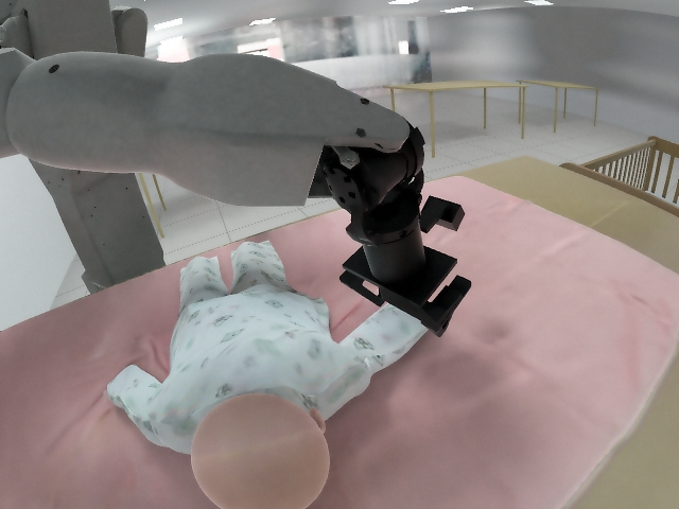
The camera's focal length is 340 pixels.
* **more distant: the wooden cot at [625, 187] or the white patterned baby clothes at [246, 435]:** the wooden cot
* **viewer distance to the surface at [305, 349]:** 308 mm
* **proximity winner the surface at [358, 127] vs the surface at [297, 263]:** the surface at [358, 127]
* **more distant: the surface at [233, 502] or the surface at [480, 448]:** the surface at [480, 448]
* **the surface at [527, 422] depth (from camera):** 271 mm
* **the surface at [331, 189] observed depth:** 260 mm
